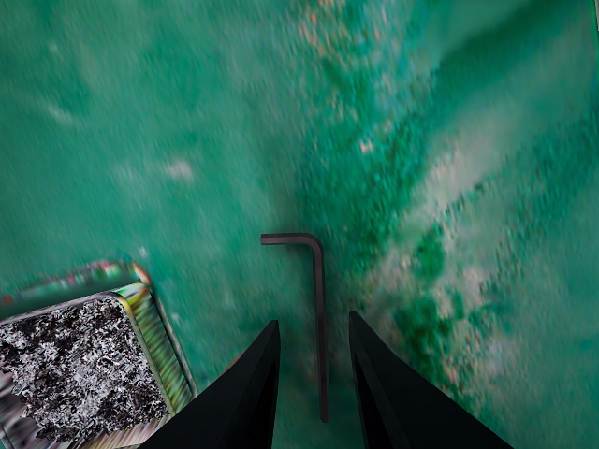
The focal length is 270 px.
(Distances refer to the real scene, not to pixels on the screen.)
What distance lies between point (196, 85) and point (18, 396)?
0.184 m

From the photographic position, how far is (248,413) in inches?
2.62

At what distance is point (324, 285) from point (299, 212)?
1.43 inches

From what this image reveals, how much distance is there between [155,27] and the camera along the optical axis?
4.57 inches

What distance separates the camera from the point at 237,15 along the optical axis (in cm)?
11.3

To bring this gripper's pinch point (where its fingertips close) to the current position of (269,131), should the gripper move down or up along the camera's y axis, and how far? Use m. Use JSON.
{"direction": "up", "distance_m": 0.084}

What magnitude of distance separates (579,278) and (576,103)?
0.249 ft

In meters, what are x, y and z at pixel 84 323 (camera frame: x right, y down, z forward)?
(-0.101, 0.047, 0.126)

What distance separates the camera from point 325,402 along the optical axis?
0.134 meters

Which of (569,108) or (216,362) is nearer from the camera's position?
(569,108)

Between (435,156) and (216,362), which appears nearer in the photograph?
(435,156)

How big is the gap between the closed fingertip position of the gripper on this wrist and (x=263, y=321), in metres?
0.035

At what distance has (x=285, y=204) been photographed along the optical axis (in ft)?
0.409

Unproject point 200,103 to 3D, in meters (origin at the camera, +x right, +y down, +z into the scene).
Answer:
(-0.044, -0.054, 0.120)

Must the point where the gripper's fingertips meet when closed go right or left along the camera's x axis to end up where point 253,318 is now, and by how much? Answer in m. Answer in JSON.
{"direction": "left", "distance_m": 0.029}

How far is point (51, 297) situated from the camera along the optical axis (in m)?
0.142

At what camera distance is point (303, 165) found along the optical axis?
121 mm

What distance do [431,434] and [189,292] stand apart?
119mm

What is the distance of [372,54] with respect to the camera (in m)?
0.112

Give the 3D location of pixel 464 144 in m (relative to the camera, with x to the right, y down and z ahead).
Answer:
(0.071, -0.034, 0.115)

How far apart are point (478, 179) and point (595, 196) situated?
49 millimetres

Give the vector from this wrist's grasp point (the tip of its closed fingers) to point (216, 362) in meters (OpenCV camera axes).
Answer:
(-0.050, 0.030, 0.030)

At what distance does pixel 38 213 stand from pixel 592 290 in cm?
26.6

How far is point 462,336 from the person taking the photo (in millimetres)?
129

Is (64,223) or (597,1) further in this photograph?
(64,223)
